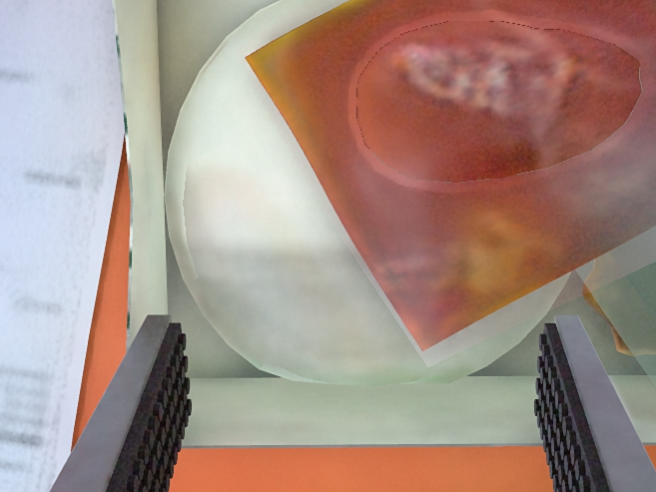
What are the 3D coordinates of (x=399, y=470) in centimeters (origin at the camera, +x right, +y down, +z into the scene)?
(1.7, 5.4, 25.2)

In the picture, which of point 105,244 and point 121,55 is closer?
point 121,55

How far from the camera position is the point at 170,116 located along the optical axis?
0.237 m

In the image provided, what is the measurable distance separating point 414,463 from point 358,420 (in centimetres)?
4.4

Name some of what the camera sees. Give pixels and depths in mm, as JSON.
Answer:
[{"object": "red sauce sachet", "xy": [573, 151], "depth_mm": 191}]

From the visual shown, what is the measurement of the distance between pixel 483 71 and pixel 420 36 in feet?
0.044

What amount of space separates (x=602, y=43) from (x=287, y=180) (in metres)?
0.065

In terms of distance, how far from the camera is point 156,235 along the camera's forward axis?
0.230 meters

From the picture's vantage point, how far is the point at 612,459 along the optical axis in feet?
0.503

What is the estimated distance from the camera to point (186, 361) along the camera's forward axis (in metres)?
0.198

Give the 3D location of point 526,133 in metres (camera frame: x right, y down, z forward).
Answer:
(0.037, -0.021, 0.191)

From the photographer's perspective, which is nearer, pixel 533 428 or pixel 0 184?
pixel 533 428

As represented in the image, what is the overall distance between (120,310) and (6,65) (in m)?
0.061

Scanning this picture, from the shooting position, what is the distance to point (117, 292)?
248 mm

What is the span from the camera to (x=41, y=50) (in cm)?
23.7

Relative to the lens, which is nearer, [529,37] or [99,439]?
[99,439]

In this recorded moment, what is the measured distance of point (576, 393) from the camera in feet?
0.562

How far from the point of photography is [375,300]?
0.208 meters
